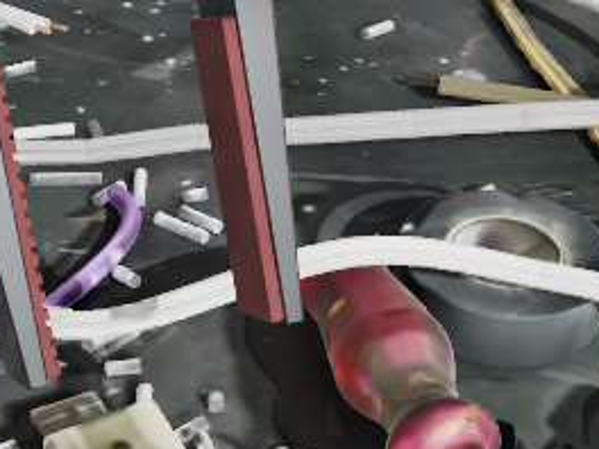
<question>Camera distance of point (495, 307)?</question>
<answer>18.6 inches.</answer>
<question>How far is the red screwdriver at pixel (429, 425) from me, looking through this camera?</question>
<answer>15.9 inches.</answer>
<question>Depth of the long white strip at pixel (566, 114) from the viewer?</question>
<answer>21.9 inches.</answer>
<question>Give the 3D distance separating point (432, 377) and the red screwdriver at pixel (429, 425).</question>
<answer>0.8 inches.</answer>
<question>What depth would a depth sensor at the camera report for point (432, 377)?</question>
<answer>16.6 inches.</answer>
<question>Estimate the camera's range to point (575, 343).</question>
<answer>19.1 inches.</answer>
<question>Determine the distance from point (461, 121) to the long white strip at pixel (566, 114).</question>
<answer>1.4 inches.</answer>
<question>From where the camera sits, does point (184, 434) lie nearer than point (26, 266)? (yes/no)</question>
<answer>No.</answer>
